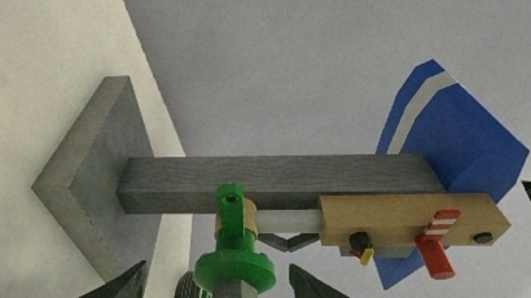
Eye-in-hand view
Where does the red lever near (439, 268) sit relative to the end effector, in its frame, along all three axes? Move the gripper 155mm to the right, 1mm up and 32mm forward.
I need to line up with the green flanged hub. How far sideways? Looks like 13mm to the right.
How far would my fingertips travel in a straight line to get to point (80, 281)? Distance is 150mm.
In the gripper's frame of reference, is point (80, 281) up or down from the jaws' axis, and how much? The up/down offset of point (80, 281) from the tool axis, in the tool frame, is 26mm down.
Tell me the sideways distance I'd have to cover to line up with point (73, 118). It's 126mm to the left.
